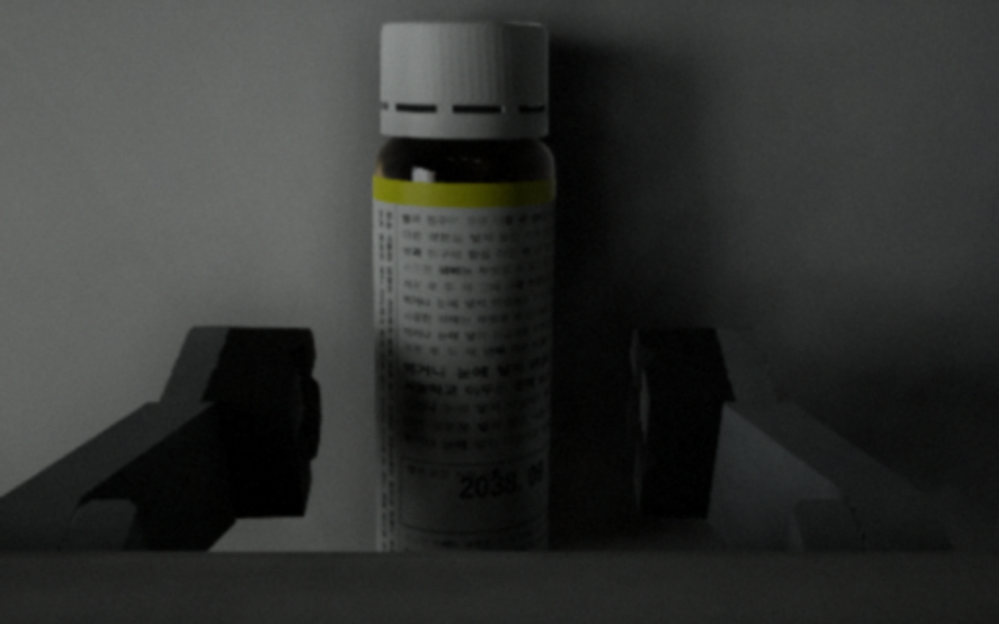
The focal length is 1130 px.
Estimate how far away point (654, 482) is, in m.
0.132
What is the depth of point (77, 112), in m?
0.159
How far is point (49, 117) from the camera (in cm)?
15.9
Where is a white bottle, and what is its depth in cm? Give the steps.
Position in the image: (439, 470)
Edge pixels: (375, 344), (552, 344)
Size in the image = 552 - 375 = 177 px
Real size ≈ 2.3 cm
Depth = focal length × real size / size in the image = 1130 × 2.3 / 177 = 14.7 cm
